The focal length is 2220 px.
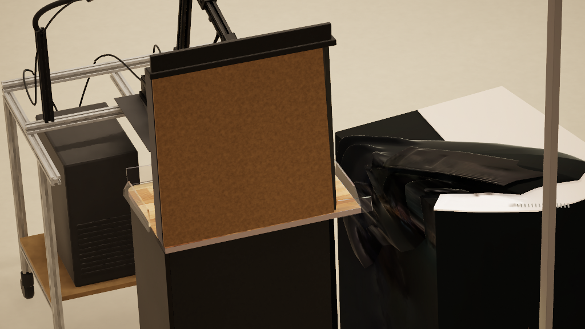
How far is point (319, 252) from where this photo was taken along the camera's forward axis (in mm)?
4276

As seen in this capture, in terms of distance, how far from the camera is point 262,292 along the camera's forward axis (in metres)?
4.272

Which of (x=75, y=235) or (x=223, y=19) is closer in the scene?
(x=223, y=19)

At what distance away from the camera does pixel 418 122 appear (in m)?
4.669

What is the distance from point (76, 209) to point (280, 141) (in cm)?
68.0

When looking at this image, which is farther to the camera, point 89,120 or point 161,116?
point 89,120

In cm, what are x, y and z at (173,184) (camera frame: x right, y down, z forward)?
(-22.0, 3.7, 409.6)

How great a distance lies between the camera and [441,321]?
14.639 ft

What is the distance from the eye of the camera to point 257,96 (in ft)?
13.361

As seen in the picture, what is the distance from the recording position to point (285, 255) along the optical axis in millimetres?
4251

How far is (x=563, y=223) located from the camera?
444.3 centimetres

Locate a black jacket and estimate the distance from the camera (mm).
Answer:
[432, 162], 4421 mm

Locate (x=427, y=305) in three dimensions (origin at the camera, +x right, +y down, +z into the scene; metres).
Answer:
(0.273, 0.287, 4.494)

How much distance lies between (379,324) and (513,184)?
50.6cm

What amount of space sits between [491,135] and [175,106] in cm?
85.3

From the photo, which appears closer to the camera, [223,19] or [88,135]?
[223,19]

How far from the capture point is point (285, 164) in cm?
415.9

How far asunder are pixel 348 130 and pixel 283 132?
0.540 metres
